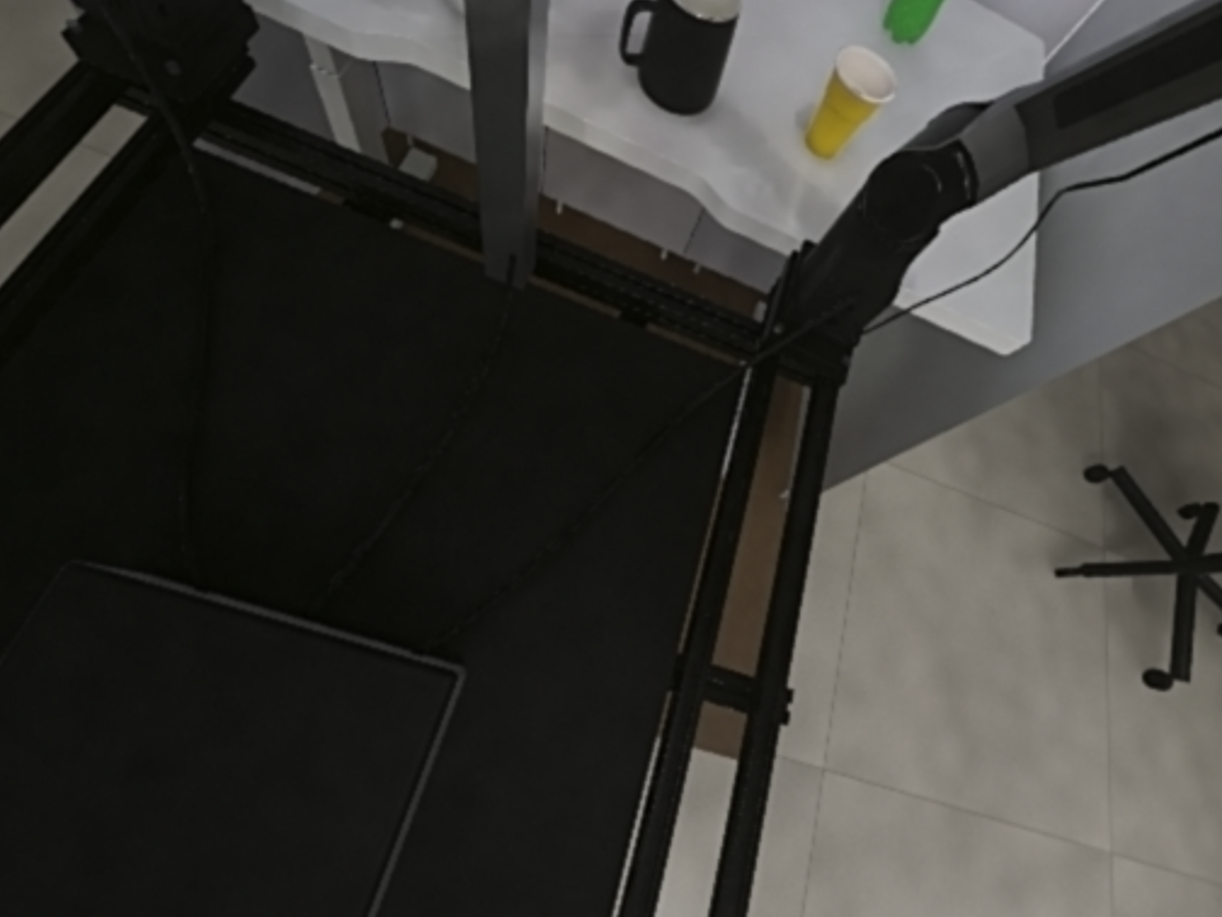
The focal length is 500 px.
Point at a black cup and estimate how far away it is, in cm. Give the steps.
Location: (672, 54)
Edges: (623, 18), (729, 48)
Size in pixels = √((729 − 623)² + (48 − 18)²) = 110 px
Actual size ≈ 11.0 cm
Distance from the camera = focal length × actual size ÷ size in pixels = 500 × 11.0 ÷ 110 = 50.0 cm
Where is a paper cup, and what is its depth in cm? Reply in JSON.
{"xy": [832, 127], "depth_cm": 55.4}
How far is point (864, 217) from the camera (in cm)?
37.5
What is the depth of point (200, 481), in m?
0.35
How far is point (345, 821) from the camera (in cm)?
26.9
